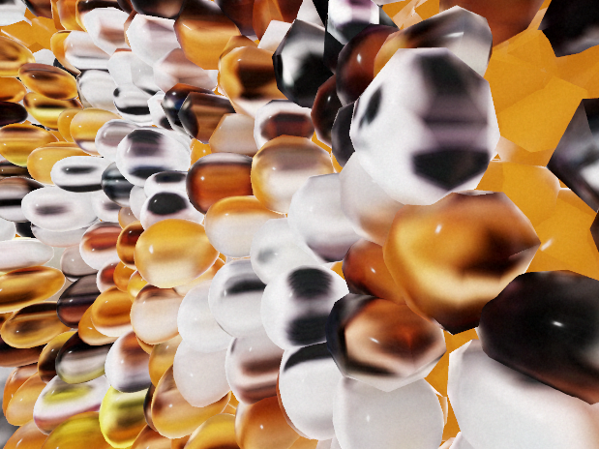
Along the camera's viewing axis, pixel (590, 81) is 0.070 m out.
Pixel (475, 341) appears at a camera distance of 0.076 m.
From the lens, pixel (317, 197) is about 0.096 m away.
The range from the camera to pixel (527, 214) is 0.076 m.
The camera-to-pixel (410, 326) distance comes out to 0.073 m.
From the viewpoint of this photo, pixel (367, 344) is 0.074 m away.
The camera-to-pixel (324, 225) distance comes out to 0.094 m.
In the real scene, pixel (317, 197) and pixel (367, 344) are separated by 0.054 m, point to point.
